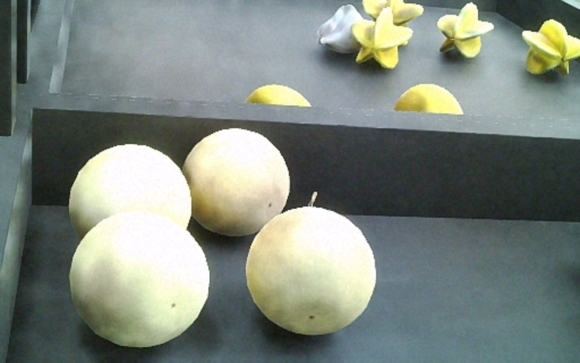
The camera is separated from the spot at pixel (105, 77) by 859 mm.
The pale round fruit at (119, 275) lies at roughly 408 mm from the camera.
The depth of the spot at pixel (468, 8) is 1089 mm.
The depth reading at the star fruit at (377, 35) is 972 mm.
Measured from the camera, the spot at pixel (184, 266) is 422 mm away.
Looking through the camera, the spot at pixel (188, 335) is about 466 mm away.
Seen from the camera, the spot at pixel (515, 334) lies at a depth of 515 mm.
